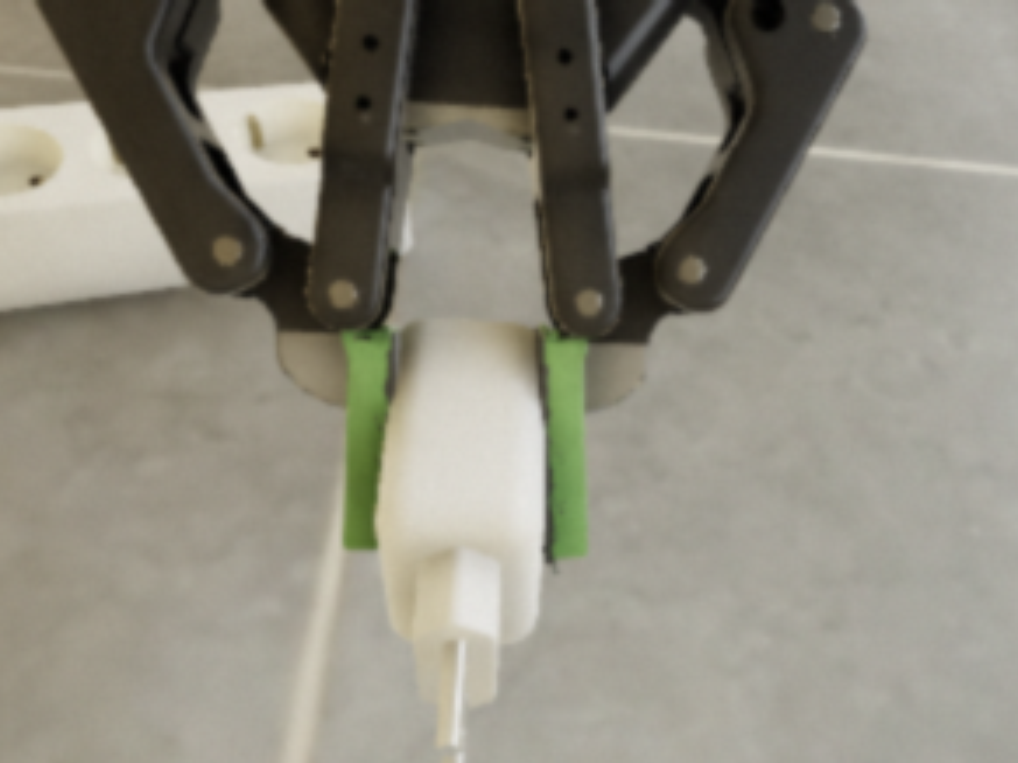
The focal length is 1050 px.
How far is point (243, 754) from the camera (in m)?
0.261
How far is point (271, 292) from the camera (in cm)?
17.7
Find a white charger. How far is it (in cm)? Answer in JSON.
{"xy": [474, 477], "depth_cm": 17.0}
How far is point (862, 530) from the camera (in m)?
0.327
